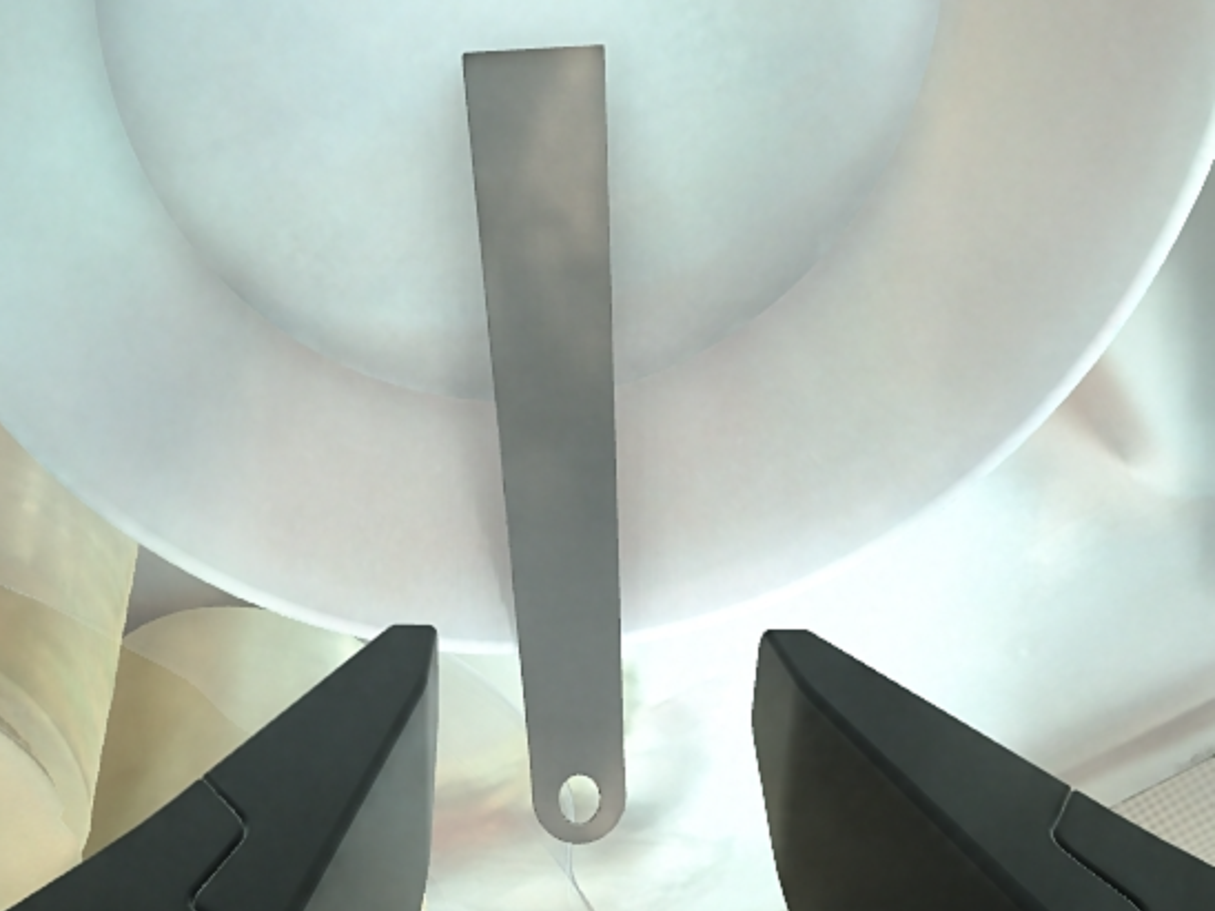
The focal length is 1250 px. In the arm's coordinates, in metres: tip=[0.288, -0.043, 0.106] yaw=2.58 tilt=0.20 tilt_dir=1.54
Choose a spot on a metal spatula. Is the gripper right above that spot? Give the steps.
Metal spatula: pixel (546, 362)
Going straight down, the gripper lands at: (522, 379)
Offset right in the picture ≈ 0.004 m
Offset up in the picture ≈ 0.001 m
Picture right, in the arm's axes = (cos(yaw), sin(yaw)) = (cos(2.58), sin(2.58)) = (-0.846, 0.533)
Picture up, in the arm's axes = (-sin(yaw), cos(yaw)) = (-0.533, -0.846)
Move = offset right × picture right + offset up × picture up = 0.004 × (-0.846, 0.533) + 0.001 × (-0.533, -0.846) = (-0.004, 0.001) m
New position = tip + move = (0.288, -0.043) + (-0.004, 0.001) = (0.284, -0.042) m
Length of the move = √((-0.004)² + 0.001²) = 0.004 m
Lined up (within 0.02 m)? 0.004 < 0.02, so yes
